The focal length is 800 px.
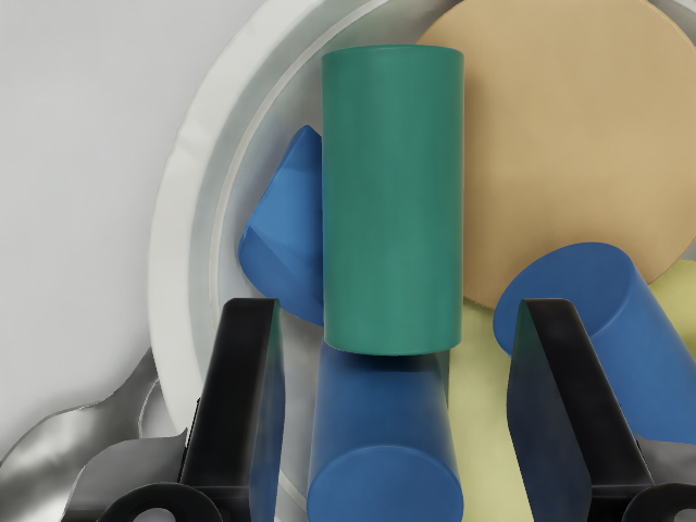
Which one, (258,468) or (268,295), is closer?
(258,468)

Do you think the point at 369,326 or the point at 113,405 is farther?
the point at 113,405

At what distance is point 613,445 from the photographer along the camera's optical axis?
0.277 feet

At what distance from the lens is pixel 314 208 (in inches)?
6.85

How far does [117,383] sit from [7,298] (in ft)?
0.121

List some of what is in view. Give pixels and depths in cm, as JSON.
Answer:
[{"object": "green cylinder", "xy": [373, 123], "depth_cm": 15.2}]

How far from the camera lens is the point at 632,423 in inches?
5.93

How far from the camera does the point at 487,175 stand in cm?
17.4

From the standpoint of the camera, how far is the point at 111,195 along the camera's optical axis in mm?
213

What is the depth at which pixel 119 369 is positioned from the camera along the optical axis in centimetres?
21.2

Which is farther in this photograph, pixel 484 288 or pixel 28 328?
pixel 28 328

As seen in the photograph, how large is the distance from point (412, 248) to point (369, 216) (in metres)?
0.010

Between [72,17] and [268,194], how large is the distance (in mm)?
89

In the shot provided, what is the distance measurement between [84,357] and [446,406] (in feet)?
0.327

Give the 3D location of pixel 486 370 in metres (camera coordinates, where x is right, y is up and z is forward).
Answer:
(0.031, -0.025, 0.179)

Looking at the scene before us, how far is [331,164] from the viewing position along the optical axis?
15.9cm

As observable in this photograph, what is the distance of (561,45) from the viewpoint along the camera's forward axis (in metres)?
0.166

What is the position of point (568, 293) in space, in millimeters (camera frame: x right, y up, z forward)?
(42, -6, 151)
